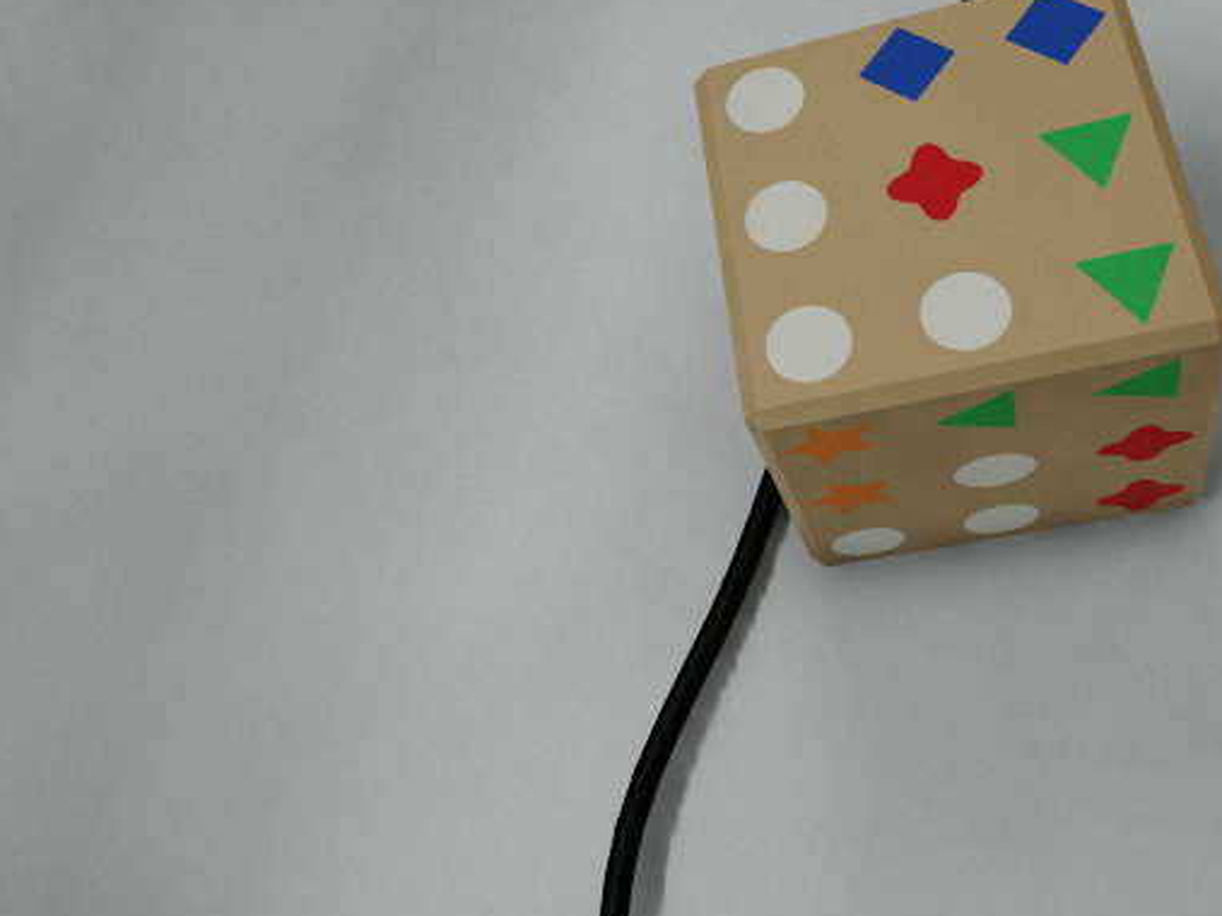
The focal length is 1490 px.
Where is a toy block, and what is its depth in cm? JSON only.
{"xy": [1018, 150], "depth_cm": 19.1}
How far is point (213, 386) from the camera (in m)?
0.290
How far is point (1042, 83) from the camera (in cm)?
19.4
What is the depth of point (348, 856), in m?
0.239
